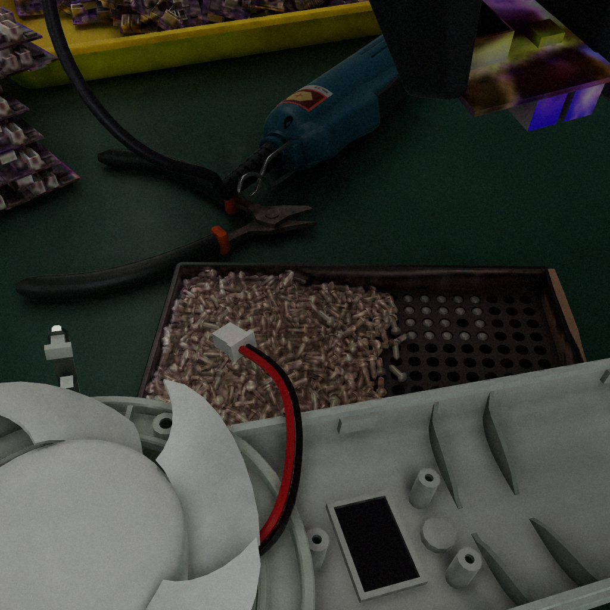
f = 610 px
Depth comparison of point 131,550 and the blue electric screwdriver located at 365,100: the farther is the blue electric screwdriver located at 365,100.
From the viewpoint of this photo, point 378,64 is 32.9 centimetres away.
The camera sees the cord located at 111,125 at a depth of 22.9 centimetres.
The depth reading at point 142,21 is 43.2 centimetres.
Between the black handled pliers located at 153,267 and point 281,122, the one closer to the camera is the black handled pliers located at 153,267.
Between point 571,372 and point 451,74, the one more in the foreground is point 451,74.
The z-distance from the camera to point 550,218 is 28.0 centimetres.
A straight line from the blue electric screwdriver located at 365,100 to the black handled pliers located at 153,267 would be 13.7 centimetres long.
